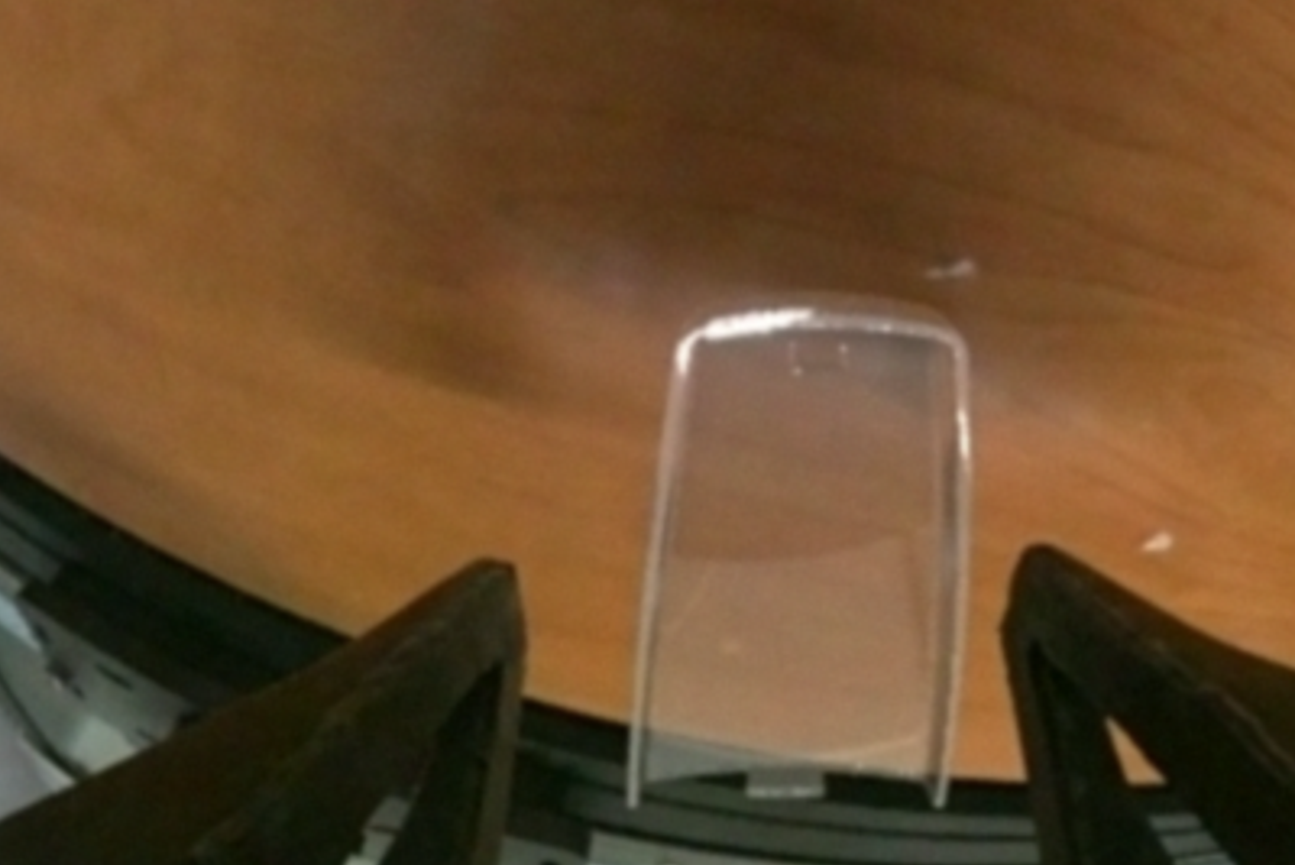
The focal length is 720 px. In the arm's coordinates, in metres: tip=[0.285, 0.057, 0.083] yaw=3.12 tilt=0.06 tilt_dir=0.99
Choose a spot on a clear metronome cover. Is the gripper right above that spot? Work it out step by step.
Clear metronome cover: at (862, 562)
Going straight down, the gripper lands at: (766, 485)
Offset right in the image ≈ 0.018 m
Offset up in the image ≈ -0.019 m
Image right, in the arm's axes = (cos(yaw), sin(yaw)) = (cos(3.12), sin(3.12)) = (-1.000, 0.022)
Image up, in the arm's axes = (-sin(yaw), cos(yaw)) = (-0.022, -1.000)
Move = offset right × image right + offset up × image up = 0.018 × (-1.000, 0.022) + (-0.019) × (-0.022, -1.000) = (-0.018, 0.019) m
Target = tip + move = (0.285, 0.057) + (-0.018, 0.019) = (0.267, 0.076) m
Distance to move = √((-0.018)² + 0.019²) = 0.026 m
Lined up (within 0.02 m)? 0.026 ≥ 0.02, so no
